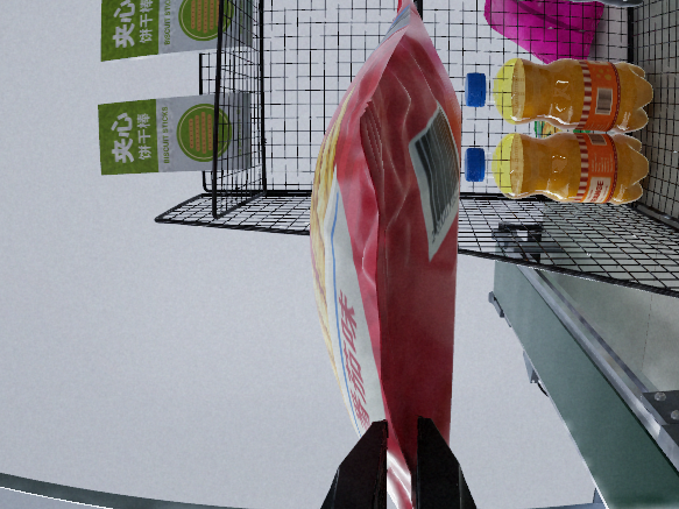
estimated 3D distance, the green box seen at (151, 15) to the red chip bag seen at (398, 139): 0.427 m
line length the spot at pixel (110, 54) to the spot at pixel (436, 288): 0.445 m
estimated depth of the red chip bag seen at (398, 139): 0.100 m
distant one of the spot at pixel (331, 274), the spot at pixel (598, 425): the spot at pixel (598, 425)
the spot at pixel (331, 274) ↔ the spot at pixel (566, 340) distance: 0.381 m
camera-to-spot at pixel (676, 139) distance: 0.375 m
